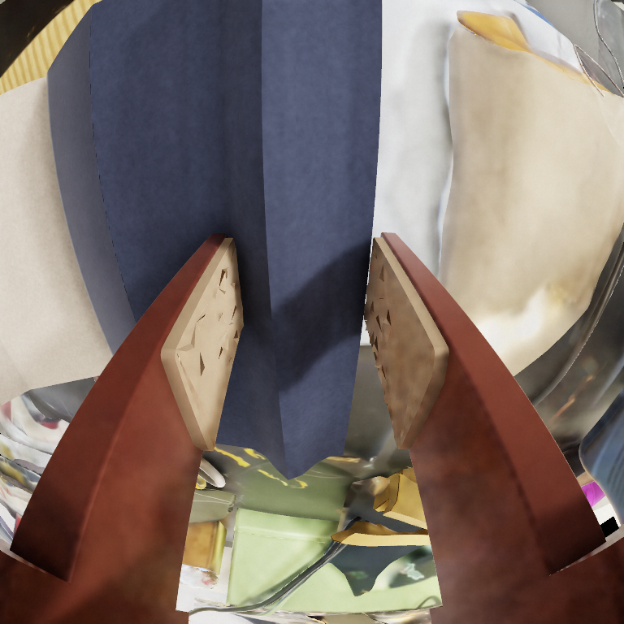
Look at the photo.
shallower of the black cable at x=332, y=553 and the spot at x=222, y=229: the spot at x=222, y=229
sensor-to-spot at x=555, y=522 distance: 1.5 centimeters
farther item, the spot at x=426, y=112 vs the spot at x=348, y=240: the spot at x=426, y=112
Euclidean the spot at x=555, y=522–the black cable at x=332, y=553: 27.3 centimeters
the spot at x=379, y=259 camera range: 6.0 centimeters
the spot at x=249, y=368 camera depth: 8.6 centimeters
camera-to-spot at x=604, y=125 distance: 7.0 centimeters
